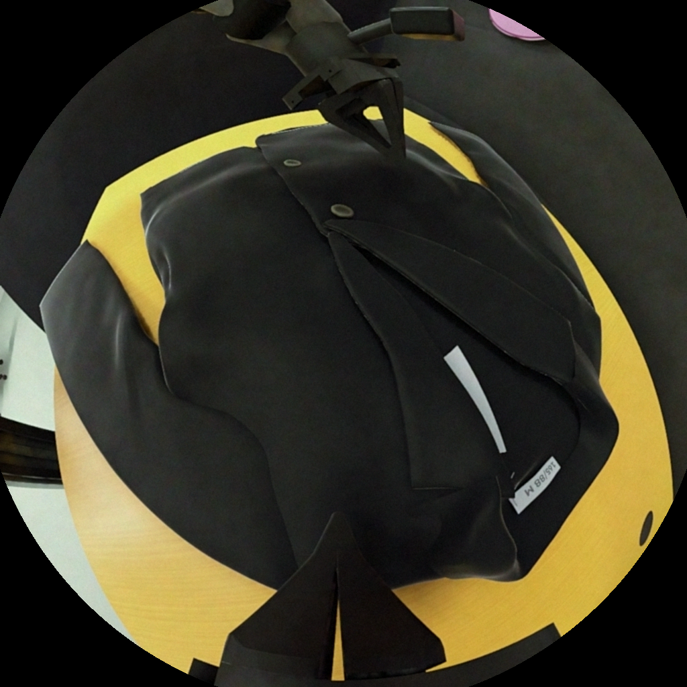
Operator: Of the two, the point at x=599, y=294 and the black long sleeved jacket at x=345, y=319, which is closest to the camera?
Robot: The black long sleeved jacket at x=345, y=319.
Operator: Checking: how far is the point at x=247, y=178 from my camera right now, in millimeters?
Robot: Approx. 244 mm.
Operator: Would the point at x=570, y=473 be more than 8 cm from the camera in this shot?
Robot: Yes.
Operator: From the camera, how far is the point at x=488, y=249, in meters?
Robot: Approx. 0.212 m.
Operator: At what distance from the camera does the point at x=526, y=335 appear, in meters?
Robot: Approx. 0.177 m.
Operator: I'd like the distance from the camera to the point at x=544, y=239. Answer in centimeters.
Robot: Approx. 22.3 cm.
